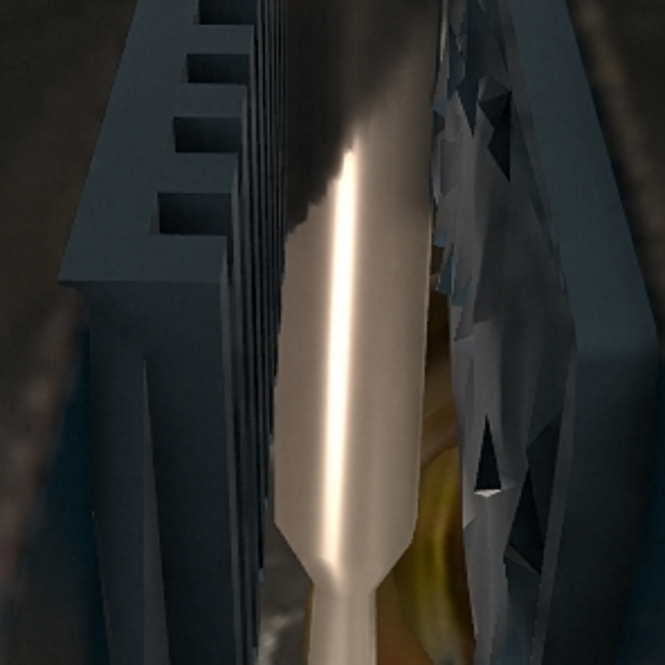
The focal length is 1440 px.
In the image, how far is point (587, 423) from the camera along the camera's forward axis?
0.116 ft

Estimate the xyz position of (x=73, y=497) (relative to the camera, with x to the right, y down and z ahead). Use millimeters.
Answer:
(-6, 4, 34)

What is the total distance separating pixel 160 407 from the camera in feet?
0.123

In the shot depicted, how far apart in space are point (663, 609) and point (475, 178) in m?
0.025

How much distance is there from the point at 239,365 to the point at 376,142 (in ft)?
0.111

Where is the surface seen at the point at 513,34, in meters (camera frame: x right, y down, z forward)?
(0.006, -0.010, 0.048)

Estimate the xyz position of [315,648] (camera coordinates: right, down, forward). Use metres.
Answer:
(-0.001, 0.020, 0.096)

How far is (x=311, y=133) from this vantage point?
0.075m

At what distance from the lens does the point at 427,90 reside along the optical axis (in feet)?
0.244

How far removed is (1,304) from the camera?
3.5 centimetres

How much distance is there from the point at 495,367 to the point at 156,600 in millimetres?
16

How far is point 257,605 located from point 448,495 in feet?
0.311

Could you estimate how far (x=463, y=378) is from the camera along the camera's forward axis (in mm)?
63

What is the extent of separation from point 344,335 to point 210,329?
4.4cm

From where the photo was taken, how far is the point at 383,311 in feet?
0.261

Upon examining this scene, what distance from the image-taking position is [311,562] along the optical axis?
90 millimetres

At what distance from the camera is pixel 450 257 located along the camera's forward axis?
0.227ft
